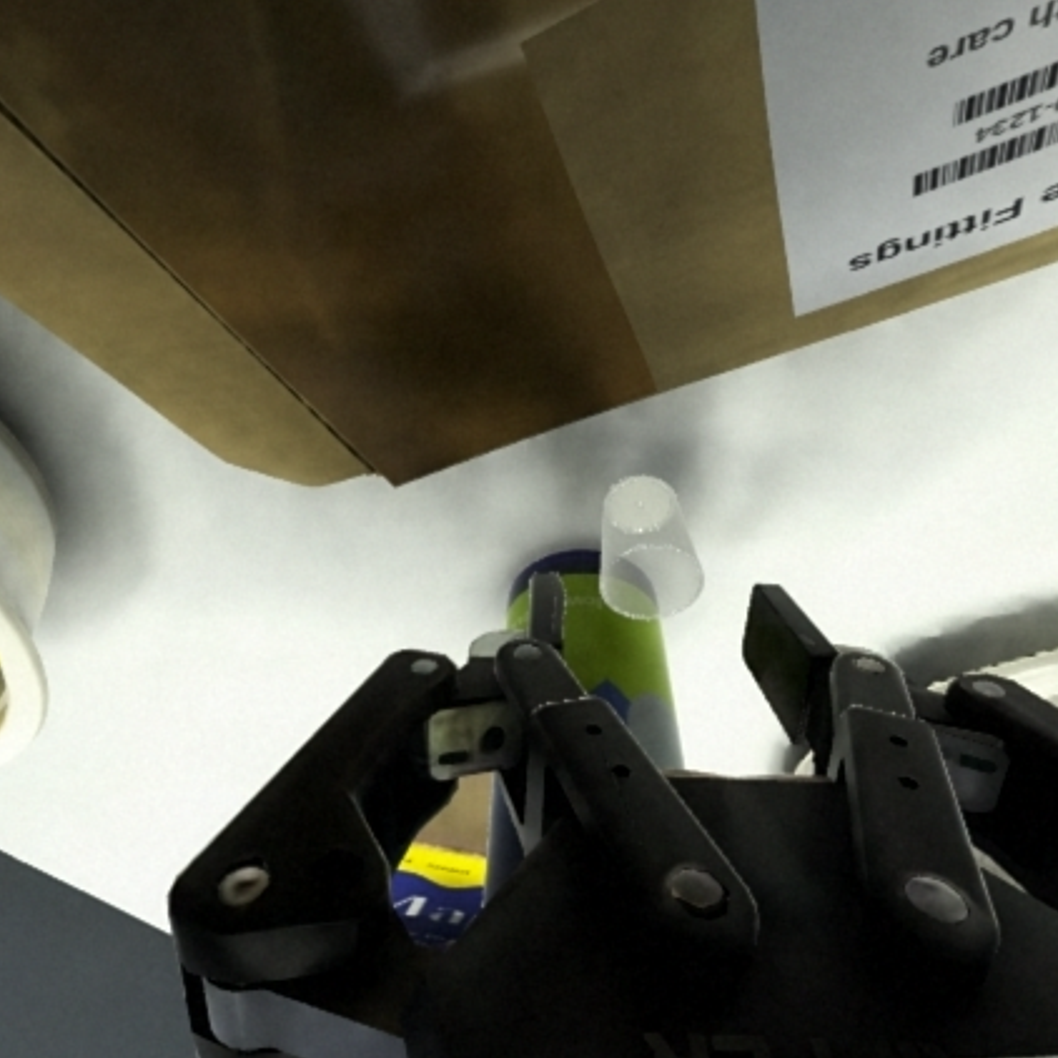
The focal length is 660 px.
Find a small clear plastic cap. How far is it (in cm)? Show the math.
Pixel: (640, 557)
Endpoints: (651, 476), (651, 619)
Size in the image = 619 - 476 = 143 px
Physical size ≈ 4.1 cm
Depth = focal length * physical size / size in the image = 660 * 4.1 / 143 = 18.9 cm
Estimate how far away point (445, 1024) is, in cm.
6.2
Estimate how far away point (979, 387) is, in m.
0.170
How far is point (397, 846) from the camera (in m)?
0.104
